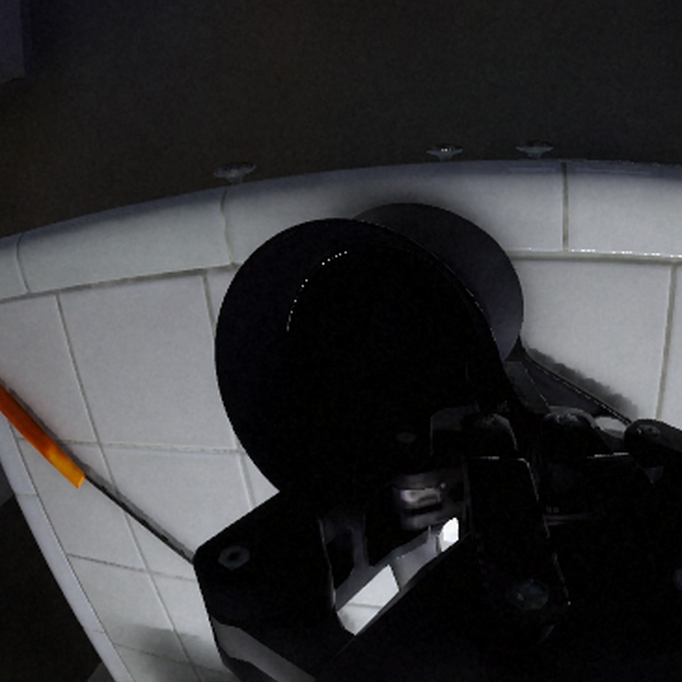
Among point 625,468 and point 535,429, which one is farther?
point 535,429

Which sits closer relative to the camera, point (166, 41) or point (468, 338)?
point (468, 338)

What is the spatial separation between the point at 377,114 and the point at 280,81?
23.1 centimetres

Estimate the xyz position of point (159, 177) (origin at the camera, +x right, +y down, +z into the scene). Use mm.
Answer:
(-448, -410, 1321)

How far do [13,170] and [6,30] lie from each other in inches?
17.27

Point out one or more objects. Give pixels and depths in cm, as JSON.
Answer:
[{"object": "orange-handled utensil", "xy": [51, 453], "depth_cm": 35.8}]

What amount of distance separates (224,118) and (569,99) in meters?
0.74

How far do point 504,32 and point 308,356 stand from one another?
3.446 ft

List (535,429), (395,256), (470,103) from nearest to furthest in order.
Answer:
(535,429) < (395,256) < (470,103)

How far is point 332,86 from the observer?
112.7cm

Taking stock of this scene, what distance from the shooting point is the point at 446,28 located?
1.02 m

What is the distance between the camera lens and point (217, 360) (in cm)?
17.1

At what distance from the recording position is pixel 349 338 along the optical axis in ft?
0.63

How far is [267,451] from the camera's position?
18.4 centimetres

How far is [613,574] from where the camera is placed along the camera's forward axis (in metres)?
0.07

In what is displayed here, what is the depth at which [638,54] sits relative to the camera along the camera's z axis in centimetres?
90.9

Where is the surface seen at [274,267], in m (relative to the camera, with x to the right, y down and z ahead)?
(-0.020, -0.022, 0.170)

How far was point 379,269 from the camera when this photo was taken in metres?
0.18
